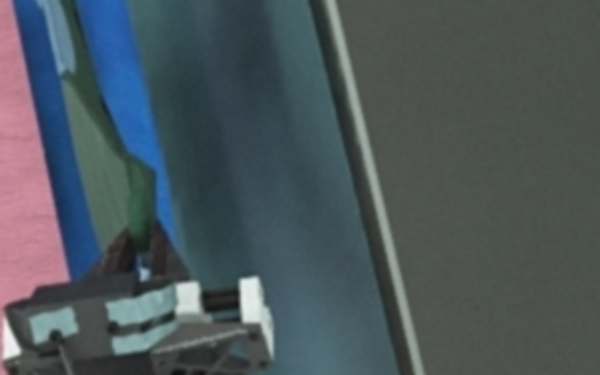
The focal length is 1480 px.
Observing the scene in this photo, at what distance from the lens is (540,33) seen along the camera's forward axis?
2.434 metres

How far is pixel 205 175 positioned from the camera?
1475 millimetres

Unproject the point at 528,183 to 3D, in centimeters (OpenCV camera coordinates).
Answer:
(36.3, -0.6, 236.3)

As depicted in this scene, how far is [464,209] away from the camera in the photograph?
233.3 centimetres

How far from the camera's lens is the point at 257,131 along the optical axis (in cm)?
129.5

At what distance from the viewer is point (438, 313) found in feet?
7.489

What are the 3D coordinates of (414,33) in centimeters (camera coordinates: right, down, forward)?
(18.4, -24.9, 239.5)

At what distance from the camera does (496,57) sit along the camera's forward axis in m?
2.409

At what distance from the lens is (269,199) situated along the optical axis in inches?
51.11

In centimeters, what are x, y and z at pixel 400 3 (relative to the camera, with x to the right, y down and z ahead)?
(16.2, -29.8, 240.4)

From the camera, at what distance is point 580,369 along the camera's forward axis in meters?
2.300

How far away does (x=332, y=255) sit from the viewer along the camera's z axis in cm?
111.8
